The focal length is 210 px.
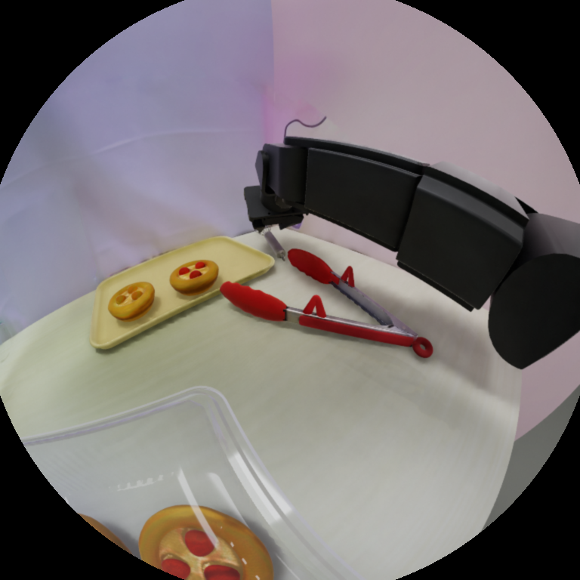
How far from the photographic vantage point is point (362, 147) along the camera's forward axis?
133mm

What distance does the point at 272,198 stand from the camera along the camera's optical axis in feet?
0.949

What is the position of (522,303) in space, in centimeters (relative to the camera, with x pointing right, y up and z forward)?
(14.8, -0.9, 7.7)

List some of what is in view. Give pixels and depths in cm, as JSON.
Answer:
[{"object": "tart", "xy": [200, 275], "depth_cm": 26.4}]

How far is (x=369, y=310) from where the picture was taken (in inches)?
9.17

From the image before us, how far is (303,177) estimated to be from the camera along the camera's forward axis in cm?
19.0

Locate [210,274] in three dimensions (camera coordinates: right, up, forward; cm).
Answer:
(-10.4, 2.0, 26.4)

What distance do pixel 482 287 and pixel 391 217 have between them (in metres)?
0.084

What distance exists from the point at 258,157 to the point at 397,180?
0.190 metres

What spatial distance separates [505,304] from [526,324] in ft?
0.081

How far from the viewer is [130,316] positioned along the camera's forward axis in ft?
0.680

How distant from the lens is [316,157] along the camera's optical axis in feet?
0.522

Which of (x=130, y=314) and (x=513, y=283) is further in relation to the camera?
(x=130, y=314)

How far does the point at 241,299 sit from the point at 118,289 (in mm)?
256

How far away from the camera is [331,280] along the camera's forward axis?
280 mm

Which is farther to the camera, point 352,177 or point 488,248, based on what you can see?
point 352,177

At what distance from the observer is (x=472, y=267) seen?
0.100m

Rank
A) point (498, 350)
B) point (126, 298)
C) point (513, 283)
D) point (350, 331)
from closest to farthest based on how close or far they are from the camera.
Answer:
point (513, 283), point (498, 350), point (350, 331), point (126, 298)
